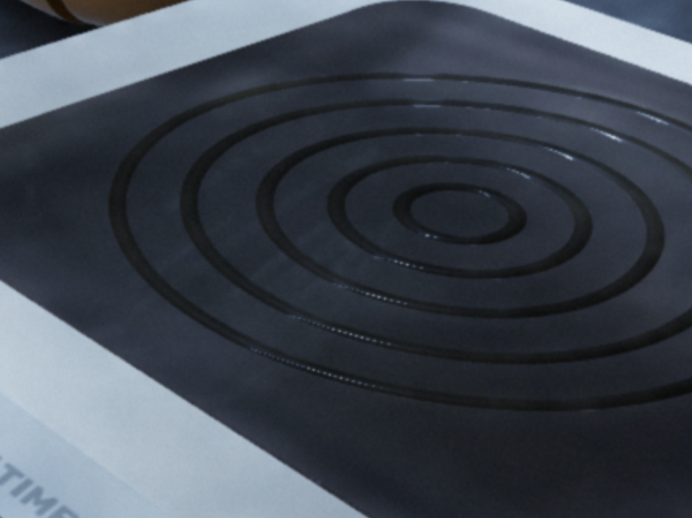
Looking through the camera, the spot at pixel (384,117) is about 253 mm away.
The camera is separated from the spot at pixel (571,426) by 189 mm.
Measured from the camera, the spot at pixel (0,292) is 205 mm away.
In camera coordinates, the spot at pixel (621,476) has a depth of 182 mm.
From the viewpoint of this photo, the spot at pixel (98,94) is 254 mm away.
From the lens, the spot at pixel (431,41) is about 279 mm away.
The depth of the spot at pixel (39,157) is 235 mm.
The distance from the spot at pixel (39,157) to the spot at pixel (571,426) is 85 mm.
